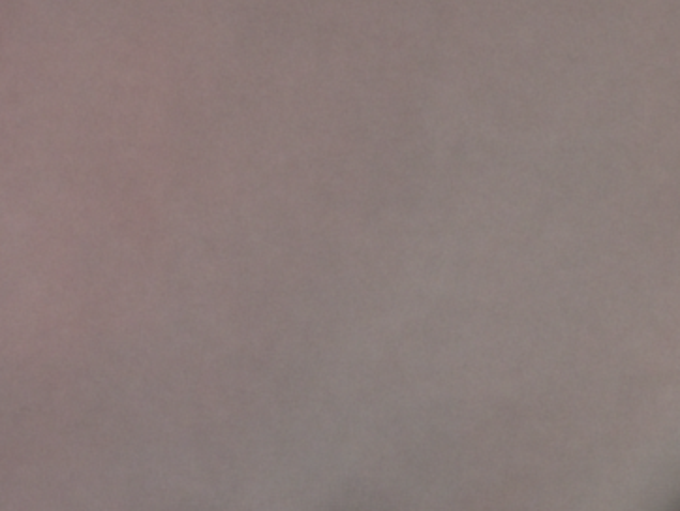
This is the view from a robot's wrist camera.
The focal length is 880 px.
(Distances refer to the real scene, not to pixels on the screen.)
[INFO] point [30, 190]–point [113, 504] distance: 4.2 cm
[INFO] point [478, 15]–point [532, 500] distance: 5.4 cm
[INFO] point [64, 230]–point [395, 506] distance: 4.9 cm
